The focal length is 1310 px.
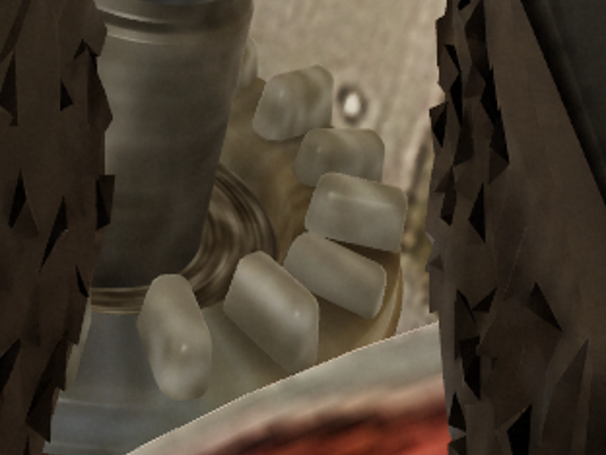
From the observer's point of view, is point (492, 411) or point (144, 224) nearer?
point (492, 411)

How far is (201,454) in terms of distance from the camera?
0.11 metres

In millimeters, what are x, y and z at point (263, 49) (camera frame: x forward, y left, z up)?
(280, 8, 38)

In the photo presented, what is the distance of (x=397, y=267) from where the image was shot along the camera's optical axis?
0.22 m

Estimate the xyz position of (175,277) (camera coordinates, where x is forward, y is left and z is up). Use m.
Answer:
(0.188, 0.018, -0.007)

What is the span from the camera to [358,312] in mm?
205

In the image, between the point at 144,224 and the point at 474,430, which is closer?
the point at 474,430

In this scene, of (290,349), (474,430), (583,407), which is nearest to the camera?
(583,407)

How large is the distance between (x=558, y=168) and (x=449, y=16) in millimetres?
33

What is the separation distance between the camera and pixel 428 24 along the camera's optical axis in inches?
11.44

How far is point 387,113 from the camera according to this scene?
30.3 centimetres

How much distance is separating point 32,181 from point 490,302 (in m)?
0.02

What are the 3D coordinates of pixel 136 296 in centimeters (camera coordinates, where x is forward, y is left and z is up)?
(21.1, 2.6, -1.1)

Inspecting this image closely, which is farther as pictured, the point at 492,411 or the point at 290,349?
the point at 290,349

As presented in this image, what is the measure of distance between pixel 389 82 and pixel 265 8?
3.9cm

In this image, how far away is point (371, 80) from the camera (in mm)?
295

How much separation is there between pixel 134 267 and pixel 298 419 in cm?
10.4

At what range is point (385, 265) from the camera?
217 millimetres

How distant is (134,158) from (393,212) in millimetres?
45

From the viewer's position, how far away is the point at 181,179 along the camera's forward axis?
203 millimetres

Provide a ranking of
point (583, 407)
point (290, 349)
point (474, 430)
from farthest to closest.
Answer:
1. point (290, 349)
2. point (474, 430)
3. point (583, 407)

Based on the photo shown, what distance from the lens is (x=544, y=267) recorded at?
4.3 cm
